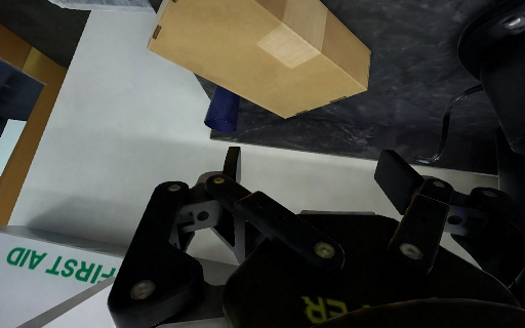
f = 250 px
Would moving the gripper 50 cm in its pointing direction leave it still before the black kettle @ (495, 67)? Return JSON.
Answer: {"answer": false}
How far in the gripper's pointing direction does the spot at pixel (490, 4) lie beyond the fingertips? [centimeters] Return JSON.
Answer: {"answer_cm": 23.6}
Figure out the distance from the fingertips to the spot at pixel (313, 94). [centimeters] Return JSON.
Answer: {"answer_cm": 33.2}
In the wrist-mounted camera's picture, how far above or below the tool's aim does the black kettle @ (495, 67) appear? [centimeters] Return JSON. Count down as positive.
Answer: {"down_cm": -2.7}
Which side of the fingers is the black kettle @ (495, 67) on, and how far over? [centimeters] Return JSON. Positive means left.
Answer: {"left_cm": -30.1}
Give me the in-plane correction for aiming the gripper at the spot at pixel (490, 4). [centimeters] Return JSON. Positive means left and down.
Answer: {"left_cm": -27.4, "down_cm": -10.3}
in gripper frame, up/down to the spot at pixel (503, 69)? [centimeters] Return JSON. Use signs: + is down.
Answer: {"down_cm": -2.6}
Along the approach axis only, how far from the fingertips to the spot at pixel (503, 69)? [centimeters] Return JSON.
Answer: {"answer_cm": 20.7}
